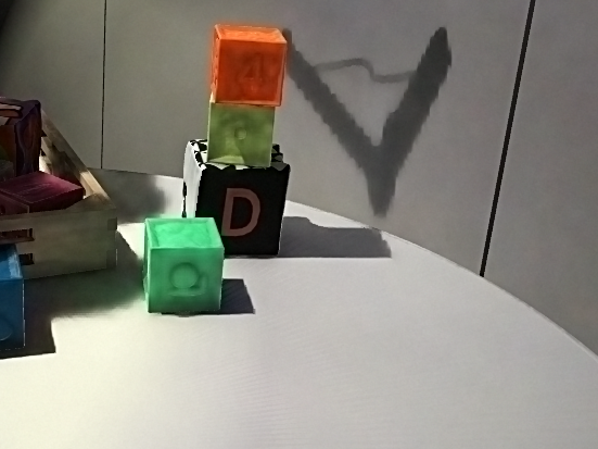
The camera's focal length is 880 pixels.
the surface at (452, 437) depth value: 55 centimetres
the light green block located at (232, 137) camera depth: 72 centimetres
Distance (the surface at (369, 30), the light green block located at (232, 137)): 69 centimetres
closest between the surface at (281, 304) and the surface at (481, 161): the surface at (281, 304)
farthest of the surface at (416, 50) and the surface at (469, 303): the surface at (416, 50)
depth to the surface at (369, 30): 135 centimetres
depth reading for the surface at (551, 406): 59 centimetres
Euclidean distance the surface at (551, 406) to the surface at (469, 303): 14 centimetres
